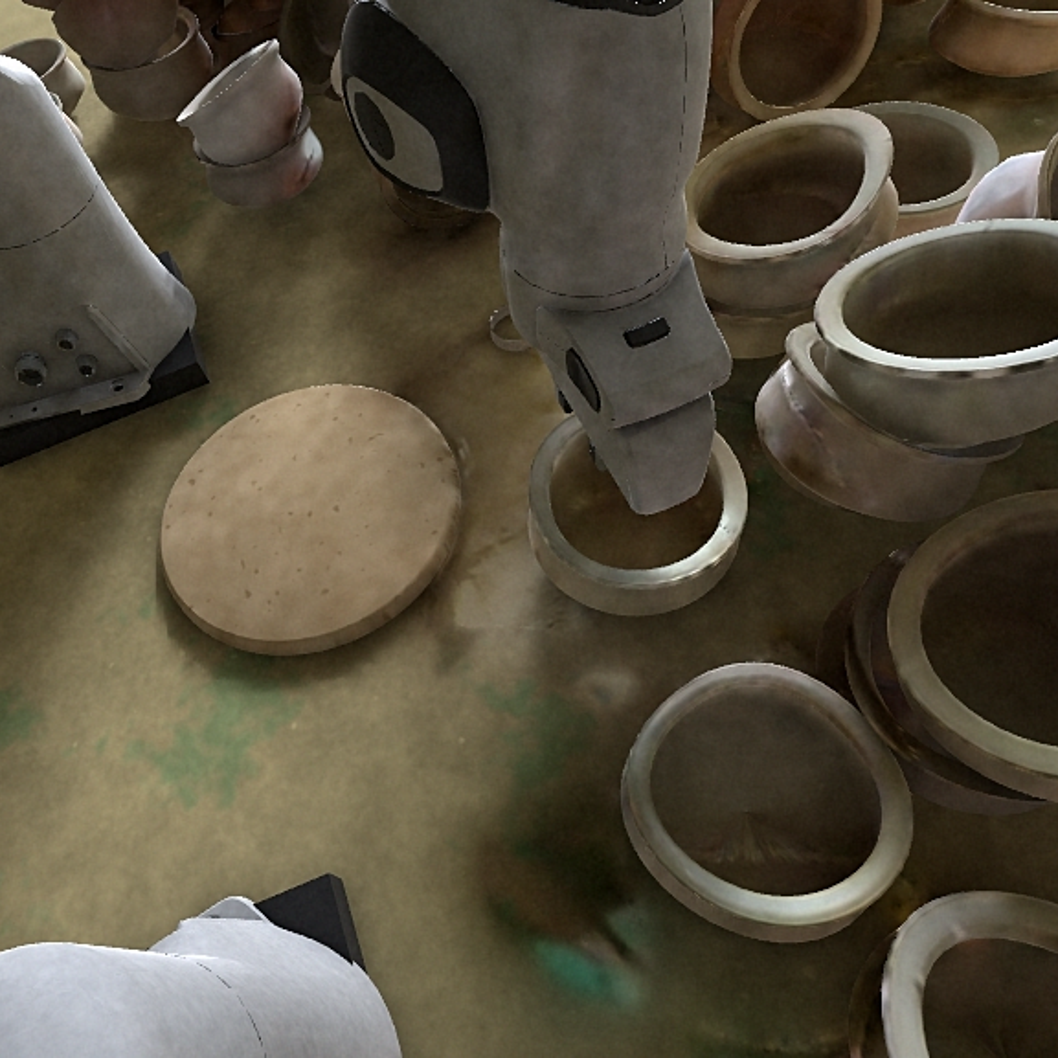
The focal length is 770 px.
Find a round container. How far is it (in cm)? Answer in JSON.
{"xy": [713, 805], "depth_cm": 43.3}
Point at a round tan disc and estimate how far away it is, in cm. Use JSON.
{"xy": [298, 570], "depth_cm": 55.1}
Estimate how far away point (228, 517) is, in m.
0.59
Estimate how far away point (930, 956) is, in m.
0.33
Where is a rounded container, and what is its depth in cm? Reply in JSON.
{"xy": [267, 179], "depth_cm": 76.0}
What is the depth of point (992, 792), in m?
0.36
